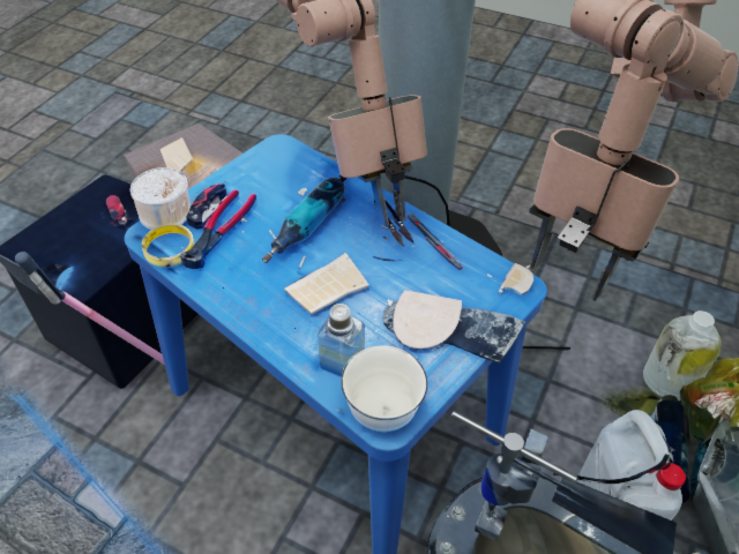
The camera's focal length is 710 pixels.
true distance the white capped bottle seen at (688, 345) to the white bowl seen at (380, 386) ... 0.8 m.
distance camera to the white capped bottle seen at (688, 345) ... 1.5 m.
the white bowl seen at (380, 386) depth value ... 1.0 m.
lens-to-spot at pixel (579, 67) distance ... 2.5 m.
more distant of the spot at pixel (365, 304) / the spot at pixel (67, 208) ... The spot at pixel (67, 208).
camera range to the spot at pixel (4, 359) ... 1.7 m.
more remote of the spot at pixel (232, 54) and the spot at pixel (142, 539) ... The spot at pixel (232, 54).
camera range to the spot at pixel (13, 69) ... 2.5 m.
